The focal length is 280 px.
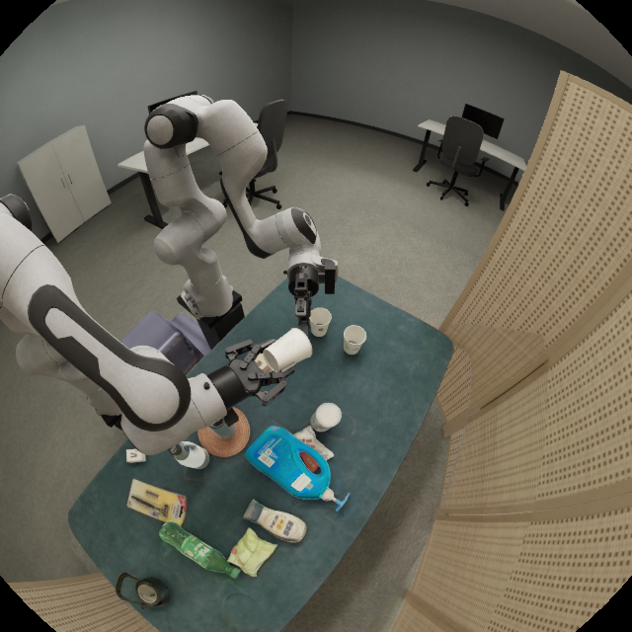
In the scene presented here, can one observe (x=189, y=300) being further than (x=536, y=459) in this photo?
Yes

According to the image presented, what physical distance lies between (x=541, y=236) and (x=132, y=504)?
151.4 cm

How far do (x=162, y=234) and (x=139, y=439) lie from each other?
1.704ft

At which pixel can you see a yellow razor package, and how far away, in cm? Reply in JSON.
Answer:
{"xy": [138, 497], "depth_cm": 57.6}

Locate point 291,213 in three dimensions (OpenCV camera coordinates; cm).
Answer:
(-5.9, -25.0, 65.7)

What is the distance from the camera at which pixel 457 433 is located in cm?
128.6

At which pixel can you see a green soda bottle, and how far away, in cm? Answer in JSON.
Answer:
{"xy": [173, 537], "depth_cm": 49.1}

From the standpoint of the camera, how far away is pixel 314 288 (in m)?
0.682

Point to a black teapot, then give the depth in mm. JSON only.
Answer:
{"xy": [161, 587], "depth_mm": 409}

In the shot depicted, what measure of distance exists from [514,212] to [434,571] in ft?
5.032

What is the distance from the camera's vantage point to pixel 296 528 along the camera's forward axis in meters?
0.559

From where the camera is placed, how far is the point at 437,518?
1086mm

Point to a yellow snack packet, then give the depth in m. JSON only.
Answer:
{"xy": [247, 548], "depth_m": 0.531}

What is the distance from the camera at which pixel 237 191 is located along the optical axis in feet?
1.952

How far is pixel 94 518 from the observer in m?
0.506

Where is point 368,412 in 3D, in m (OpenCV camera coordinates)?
(0.159, 0.290, 0.804)

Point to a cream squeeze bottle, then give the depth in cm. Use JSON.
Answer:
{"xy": [276, 524], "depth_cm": 56.1}

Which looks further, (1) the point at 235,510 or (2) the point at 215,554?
(1) the point at 235,510

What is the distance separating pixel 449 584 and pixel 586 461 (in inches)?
29.75

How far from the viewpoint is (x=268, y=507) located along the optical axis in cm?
62.3

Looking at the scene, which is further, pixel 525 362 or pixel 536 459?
pixel 525 362

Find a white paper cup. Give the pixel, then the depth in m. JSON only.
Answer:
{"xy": [291, 353], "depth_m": 0.549}

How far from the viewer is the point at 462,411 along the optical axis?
4.183 ft
